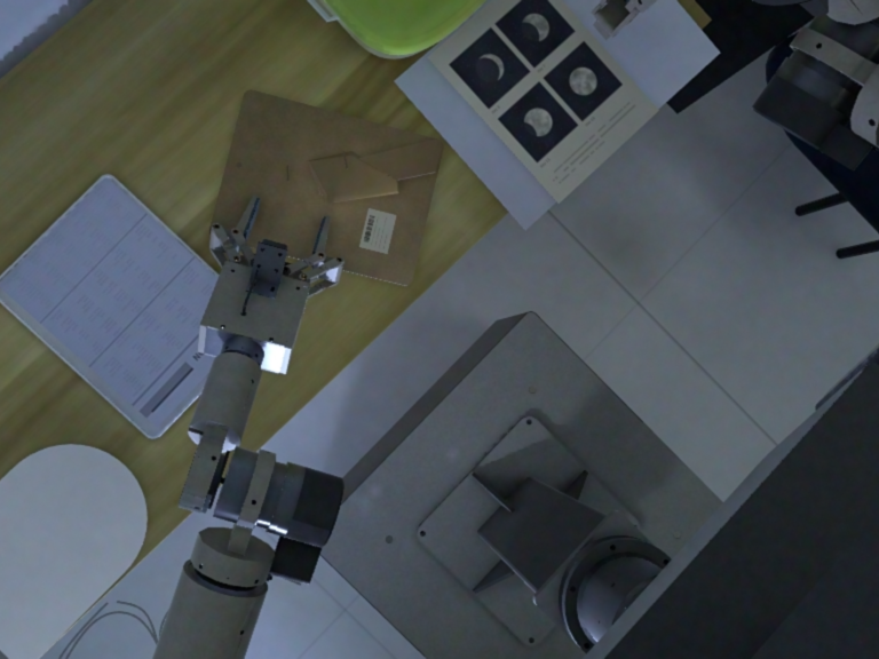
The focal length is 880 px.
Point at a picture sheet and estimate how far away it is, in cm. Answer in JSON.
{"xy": [562, 77], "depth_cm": 94.2}
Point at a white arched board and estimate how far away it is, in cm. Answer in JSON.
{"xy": [88, 532], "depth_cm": 86.8}
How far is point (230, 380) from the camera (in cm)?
72.2
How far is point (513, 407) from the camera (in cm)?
135.9
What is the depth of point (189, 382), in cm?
87.9
